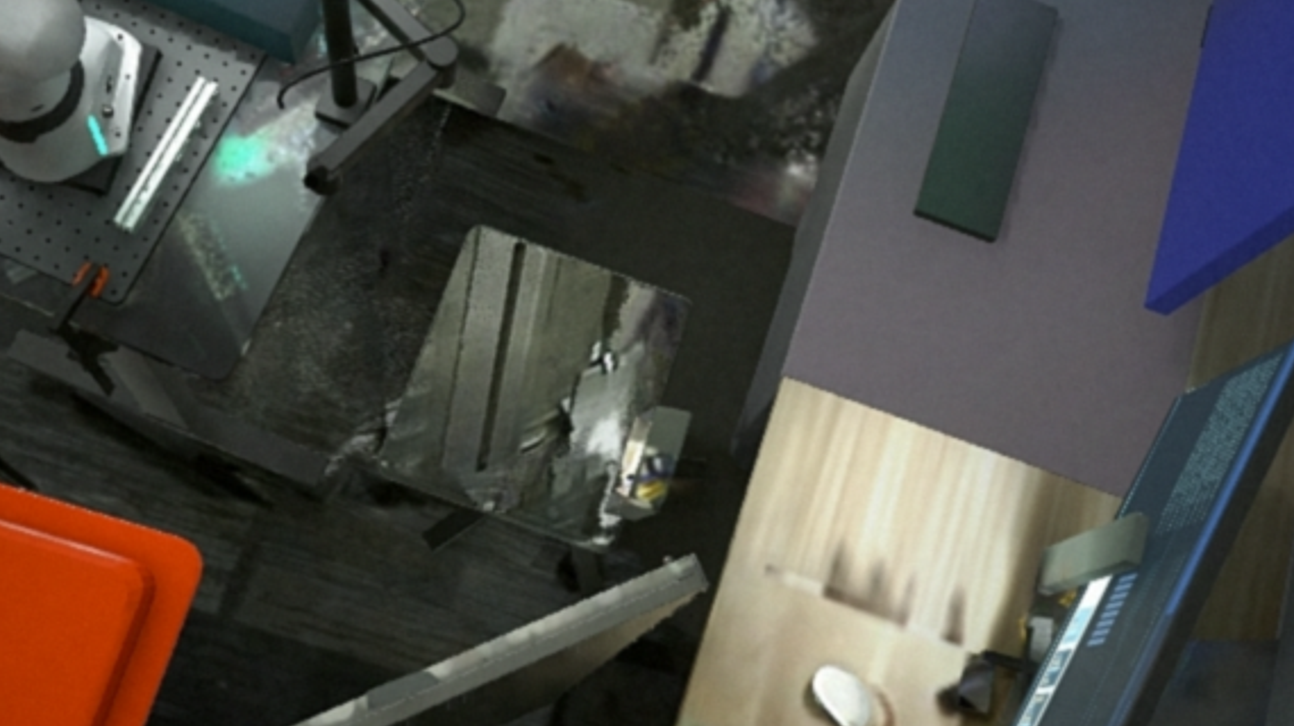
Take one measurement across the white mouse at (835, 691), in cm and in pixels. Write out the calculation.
Real size ≈ 9.7 cm
Edge pixels: (817, 672), (866, 722)
Apparent size = √((866 - 817)² + (722 - 672)²) = 70 px
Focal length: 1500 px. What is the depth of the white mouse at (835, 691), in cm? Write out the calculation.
Distance = focal length · real size / apparent size = 1500 · 9.7 / 70 = 207.9 cm
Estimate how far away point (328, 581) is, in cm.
282.2
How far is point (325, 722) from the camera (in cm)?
107.4
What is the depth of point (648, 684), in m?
2.851
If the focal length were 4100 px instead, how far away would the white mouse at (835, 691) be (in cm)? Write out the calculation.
Distance = focal length · real size / apparent size = 4100 · 9.7 / 70 = 568.1 cm
